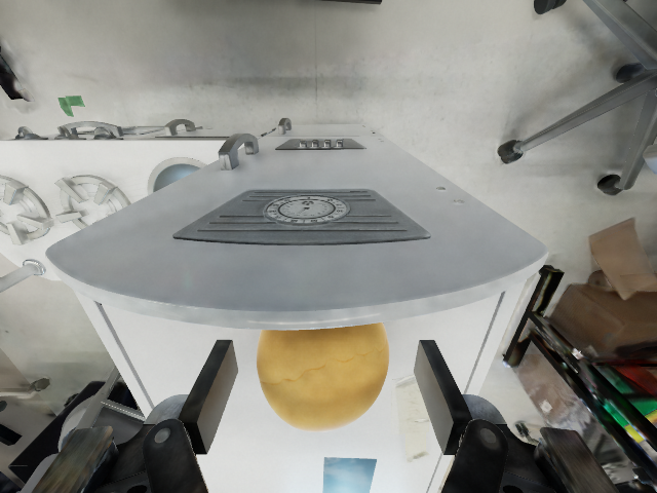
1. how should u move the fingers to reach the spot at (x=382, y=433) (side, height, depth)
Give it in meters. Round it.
Right: 0.05m, down: 0.14m, forward: 0.03m
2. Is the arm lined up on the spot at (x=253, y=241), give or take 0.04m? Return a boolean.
False
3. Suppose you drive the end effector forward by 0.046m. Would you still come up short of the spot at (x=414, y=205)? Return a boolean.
True
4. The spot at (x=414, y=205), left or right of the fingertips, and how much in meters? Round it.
Right: 0.06m
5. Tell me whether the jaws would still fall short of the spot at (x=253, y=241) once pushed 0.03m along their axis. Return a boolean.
False
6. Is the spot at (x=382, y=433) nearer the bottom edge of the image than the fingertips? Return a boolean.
True
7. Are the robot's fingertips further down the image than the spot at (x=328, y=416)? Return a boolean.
False
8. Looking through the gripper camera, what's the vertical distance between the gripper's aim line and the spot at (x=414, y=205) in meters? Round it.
Up: 0.05m
